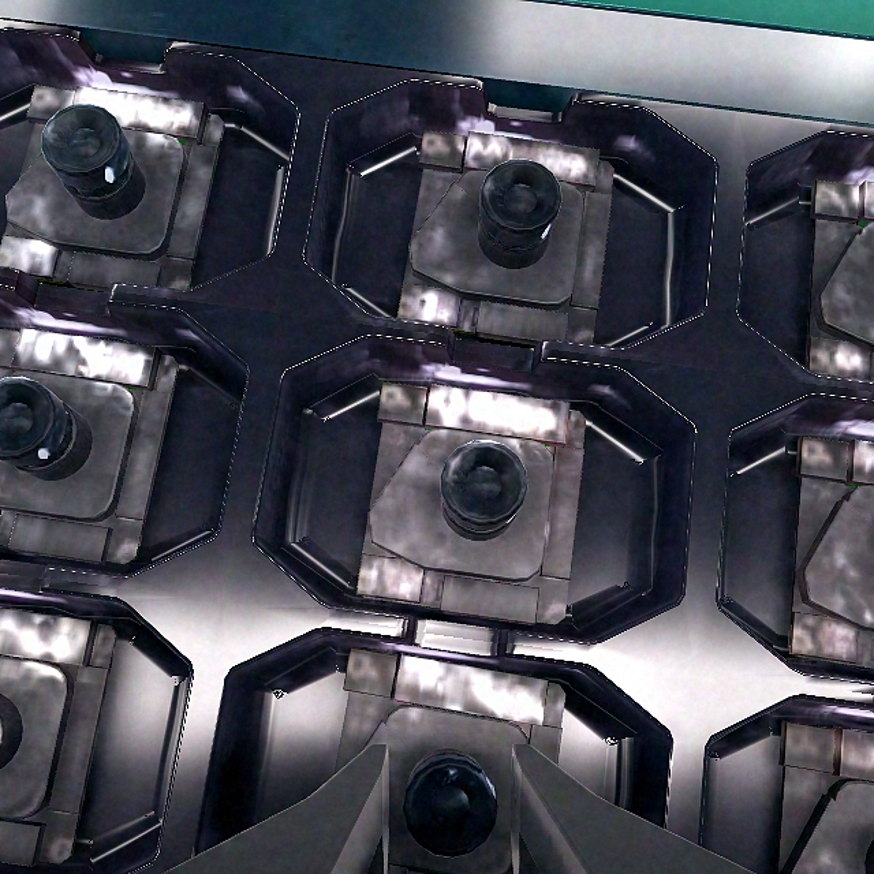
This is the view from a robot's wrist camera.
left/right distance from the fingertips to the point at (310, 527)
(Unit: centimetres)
Left 2.6 centimetres
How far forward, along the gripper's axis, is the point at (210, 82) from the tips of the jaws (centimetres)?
7.5 centimetres
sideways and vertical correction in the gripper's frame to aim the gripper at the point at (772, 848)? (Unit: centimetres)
Right 5.7 centimetres and down 2.4 centimetres
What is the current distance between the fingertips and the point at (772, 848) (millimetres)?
64 millimetres
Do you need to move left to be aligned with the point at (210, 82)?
Yes
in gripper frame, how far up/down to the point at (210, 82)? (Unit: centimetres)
Up 10.9 centimetres
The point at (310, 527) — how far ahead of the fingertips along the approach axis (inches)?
1.6 inches
